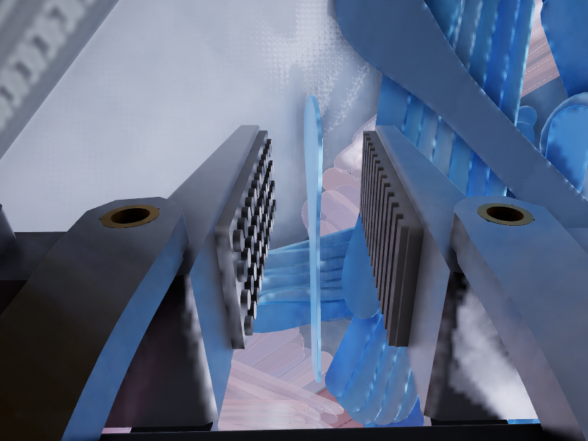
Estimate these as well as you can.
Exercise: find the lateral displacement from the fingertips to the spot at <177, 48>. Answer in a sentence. My estimate is 4.1 cm left.
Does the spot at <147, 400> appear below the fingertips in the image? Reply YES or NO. YES.
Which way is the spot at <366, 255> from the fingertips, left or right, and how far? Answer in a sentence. It's 1.8 cm right.
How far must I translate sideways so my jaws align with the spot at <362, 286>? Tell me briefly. Looks like 1.7 cm right.
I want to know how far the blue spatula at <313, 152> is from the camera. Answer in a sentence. That's 14.1 cm.
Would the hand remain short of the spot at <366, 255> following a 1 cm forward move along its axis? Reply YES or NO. YES.
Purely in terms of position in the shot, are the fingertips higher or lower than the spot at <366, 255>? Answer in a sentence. In the shot, the fingertips appear higher than the spot at <366, 255>.
